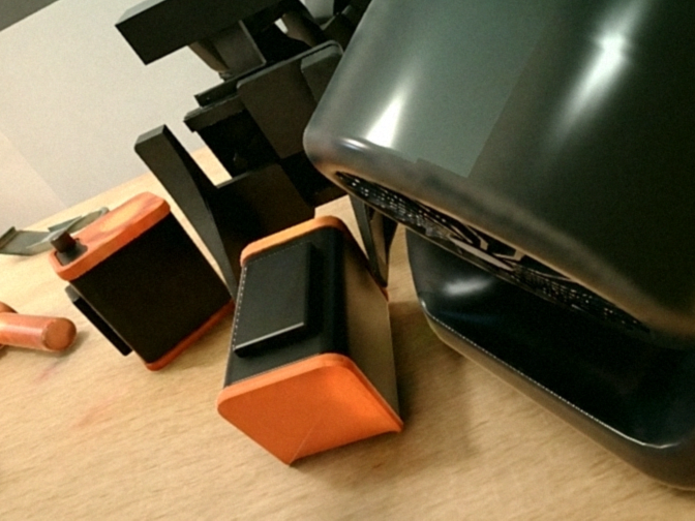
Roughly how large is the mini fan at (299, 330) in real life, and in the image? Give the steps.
Physical span ≈ 10.6 cm
Endpoints: (288, 228), (313, 453)
Apparent span = √((313 − 288)² + (453 − 228)²) = 226 px
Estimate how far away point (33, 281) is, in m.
0.588
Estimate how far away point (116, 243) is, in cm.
31.5
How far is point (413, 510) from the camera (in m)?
0.203
